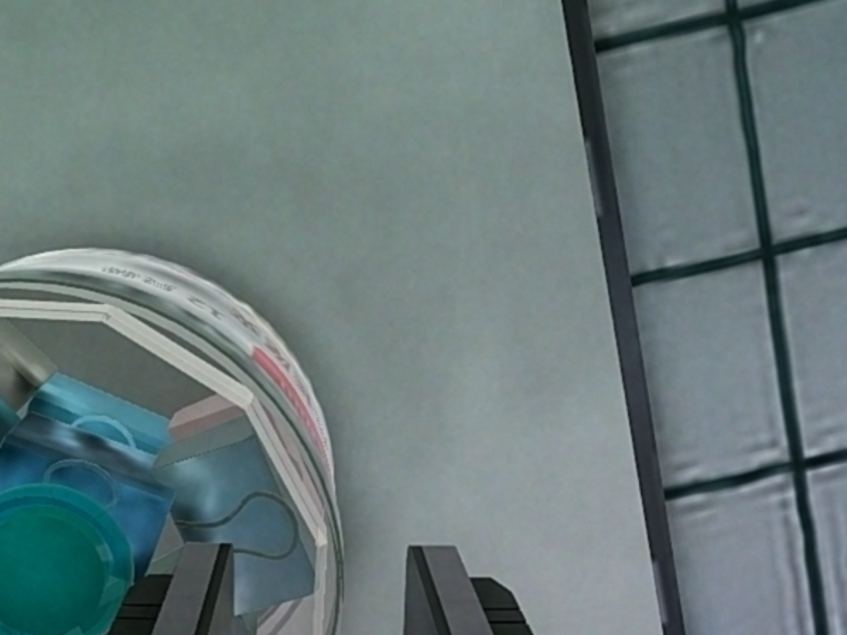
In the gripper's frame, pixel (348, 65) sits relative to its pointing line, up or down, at 82 millimeters up.
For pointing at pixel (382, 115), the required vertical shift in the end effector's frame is up.
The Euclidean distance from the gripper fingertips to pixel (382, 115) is 101 millimeters.
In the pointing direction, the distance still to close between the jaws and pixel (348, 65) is 69 millimeters.
